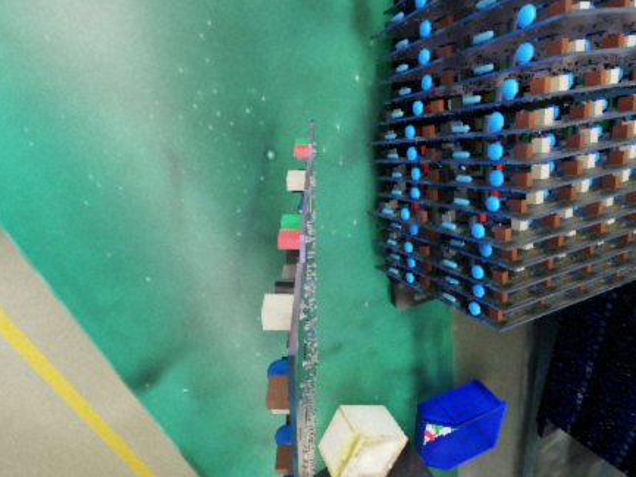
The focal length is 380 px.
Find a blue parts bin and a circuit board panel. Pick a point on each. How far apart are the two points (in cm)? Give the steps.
Blue parts bin: pixel (447, 449), depth ≈ 61.8 cm
Circuit board panel: pixel (295, 310), depth ≈ 9.3 cm
Difference across the image ≈ 35.4 cm
Depth difference = 61.8 − 9.3 = 52.5 cm
Total distance = √(difference across the image² + depth difference²) = √(35.4² + 52.5²) = 63.3 cm
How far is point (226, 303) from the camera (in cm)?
37.0
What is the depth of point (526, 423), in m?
0.772
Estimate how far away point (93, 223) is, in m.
0.292
